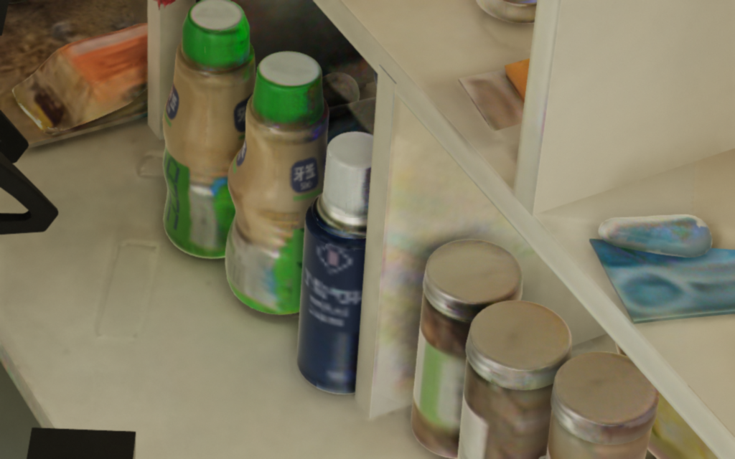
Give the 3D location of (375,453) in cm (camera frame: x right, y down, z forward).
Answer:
(0.4, 12.7, 142.9)

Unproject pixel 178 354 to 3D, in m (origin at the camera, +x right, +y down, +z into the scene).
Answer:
(-0.111, 0.074, 1.480)

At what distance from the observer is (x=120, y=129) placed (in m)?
1.635

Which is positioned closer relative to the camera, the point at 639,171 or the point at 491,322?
the point at 639,171

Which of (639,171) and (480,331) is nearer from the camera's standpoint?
(639,171)

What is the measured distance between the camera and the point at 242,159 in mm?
1457

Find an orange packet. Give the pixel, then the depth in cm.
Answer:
[61, 86], 161.9 cm

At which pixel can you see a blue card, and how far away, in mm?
(705, 288), 1164 mm

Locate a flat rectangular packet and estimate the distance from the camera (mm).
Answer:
(489, 91), 1268 mm

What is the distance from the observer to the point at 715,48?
119.2 centimetres

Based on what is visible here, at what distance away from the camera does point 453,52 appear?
4.246 ft

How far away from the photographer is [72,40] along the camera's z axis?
5.546 ft

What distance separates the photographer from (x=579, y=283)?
1.180m

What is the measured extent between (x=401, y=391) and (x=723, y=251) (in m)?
0.315

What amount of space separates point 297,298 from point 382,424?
10.0 centimetres

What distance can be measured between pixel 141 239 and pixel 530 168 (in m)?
0.427

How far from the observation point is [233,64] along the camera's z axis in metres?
1.460

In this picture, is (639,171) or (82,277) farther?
(82,277)

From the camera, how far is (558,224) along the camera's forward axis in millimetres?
1196

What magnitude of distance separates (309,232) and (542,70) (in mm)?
282
